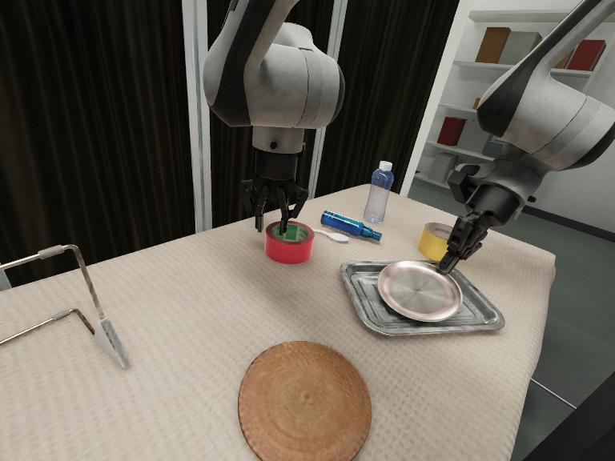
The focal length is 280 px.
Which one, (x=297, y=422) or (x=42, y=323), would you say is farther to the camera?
(x=42, y=323)

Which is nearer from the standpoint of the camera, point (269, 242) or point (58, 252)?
point (58, 252)

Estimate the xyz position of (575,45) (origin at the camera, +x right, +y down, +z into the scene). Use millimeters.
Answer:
(352, -243, 371)

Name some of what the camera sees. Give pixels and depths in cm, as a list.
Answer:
- metal wire rack (102, 335): 33.3 cm
- brown round woven coaster (290, 396): 33.0 cm
- translucent bottle (371, 210): 76.1 cm
- blue bottle (355, 230): 67.7 cm
- round metal plate (424, 291): 50.4 cm
- red tape (284, 244): 54.2 cm

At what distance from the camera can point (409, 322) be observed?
0.466 meters

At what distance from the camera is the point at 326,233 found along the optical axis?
679 mm

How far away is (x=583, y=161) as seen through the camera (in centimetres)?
41.0

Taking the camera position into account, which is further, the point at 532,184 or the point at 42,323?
the point at 532,184

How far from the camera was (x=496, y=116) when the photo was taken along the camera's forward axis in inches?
16.83

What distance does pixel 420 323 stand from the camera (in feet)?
1.531

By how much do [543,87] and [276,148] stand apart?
0.392 meters

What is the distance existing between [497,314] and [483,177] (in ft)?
0.794

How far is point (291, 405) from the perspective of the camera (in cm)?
32.1

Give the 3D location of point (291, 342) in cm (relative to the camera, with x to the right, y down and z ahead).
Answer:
(-2.3, 15.7, 39.5)

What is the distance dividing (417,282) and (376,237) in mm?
171

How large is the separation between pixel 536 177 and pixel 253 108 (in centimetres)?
47.8

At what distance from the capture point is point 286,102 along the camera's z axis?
0.341 m

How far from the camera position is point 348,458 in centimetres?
28.3
